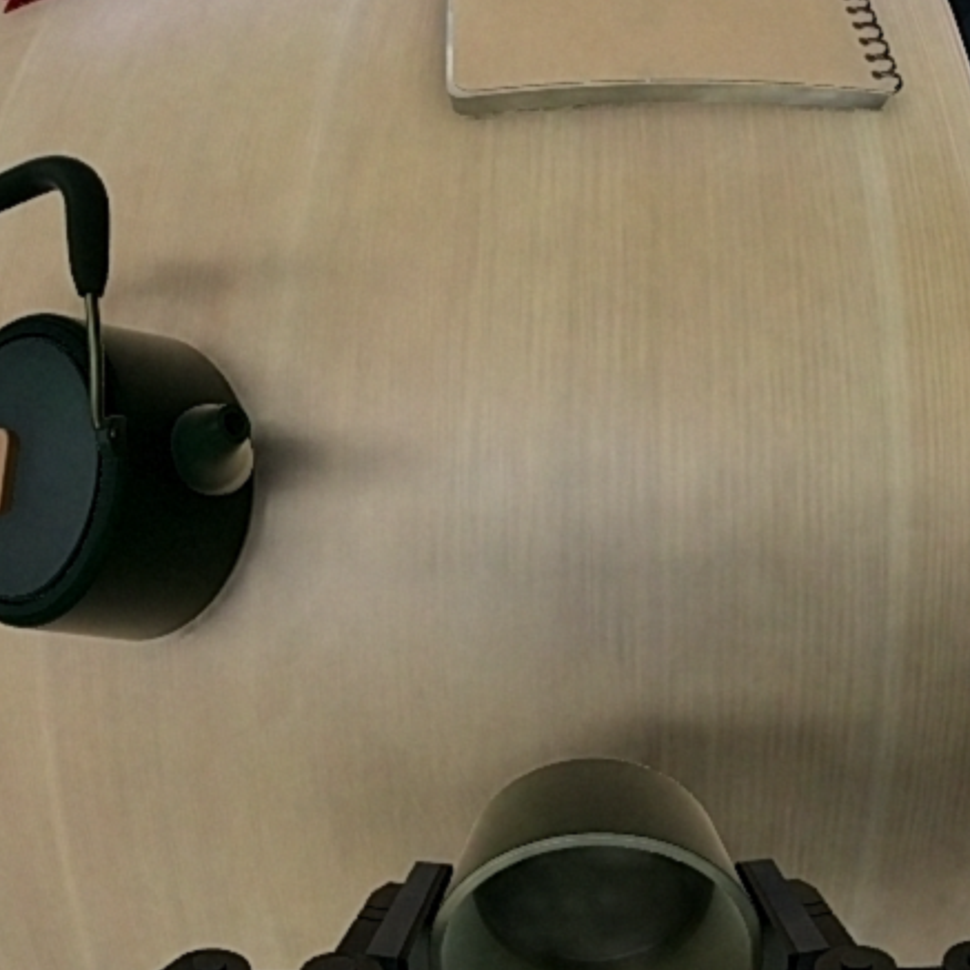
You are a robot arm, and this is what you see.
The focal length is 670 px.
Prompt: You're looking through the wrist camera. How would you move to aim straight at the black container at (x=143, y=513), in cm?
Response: left by 10.3 centimetres; up by 7.8 centimetres

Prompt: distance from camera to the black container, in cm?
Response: 13.1 centimetres

